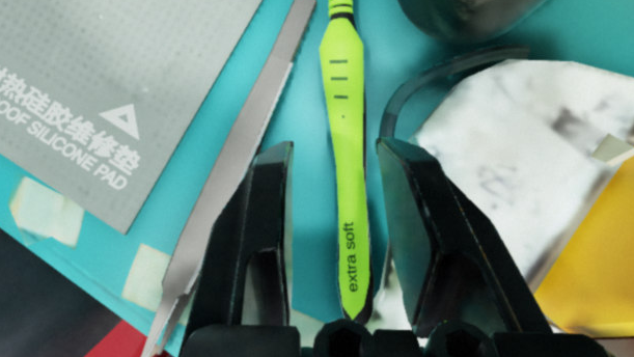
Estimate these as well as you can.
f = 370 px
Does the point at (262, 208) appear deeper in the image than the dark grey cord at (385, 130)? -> no
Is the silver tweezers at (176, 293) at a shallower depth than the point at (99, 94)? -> yes
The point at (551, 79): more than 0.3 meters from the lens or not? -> no
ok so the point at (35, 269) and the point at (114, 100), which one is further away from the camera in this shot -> the point at (35, 269)
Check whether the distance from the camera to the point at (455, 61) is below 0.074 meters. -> no
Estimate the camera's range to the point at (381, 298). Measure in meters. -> approximately 0.146 meters
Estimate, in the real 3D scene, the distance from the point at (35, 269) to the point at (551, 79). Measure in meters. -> approximately 0.266 meters
